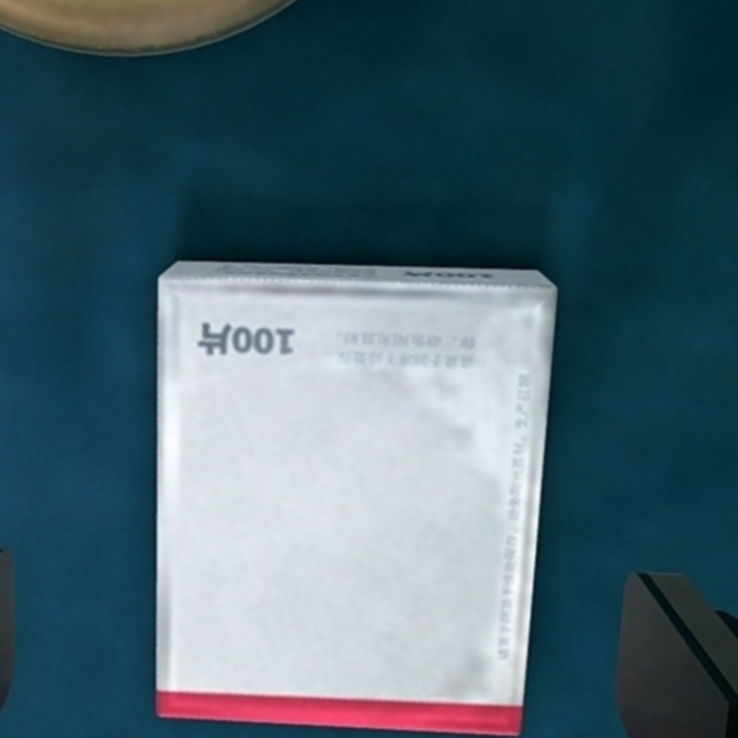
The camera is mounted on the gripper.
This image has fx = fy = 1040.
**Question:** Pixel 134,411: left or right of the hand?
**Answer:** left

**Question:** What vertical jog, in the gripper frame, puts the fingertips in line with pixel 149,357?
**Answer:** up 1.1 inches

**Question:** left/right distance from the fingertips to pixel 292,486
**Answer:** left 0.2 inches

